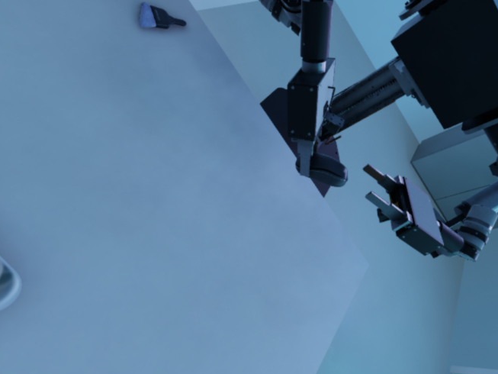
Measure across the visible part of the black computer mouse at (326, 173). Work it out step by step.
Actual span: about 5.1 cm
Endpoints: (323, 183), (332, 158)
Span in the image = sqrt((332 - 323)^2 + (183 - 158)^2) = 27 px
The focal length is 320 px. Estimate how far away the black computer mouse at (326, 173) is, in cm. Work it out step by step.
Depth = focal length * actual span / span in the image = 320 * 5.1 / 27 = 60.4 cm
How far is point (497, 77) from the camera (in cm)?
87.6
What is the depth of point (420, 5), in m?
0.832
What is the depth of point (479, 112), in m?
0.952
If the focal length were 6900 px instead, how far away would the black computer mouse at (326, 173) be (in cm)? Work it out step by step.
Depth = focal length * actual span / span in the image = 6900 * 5.1 / 27 = 1303.3 cm
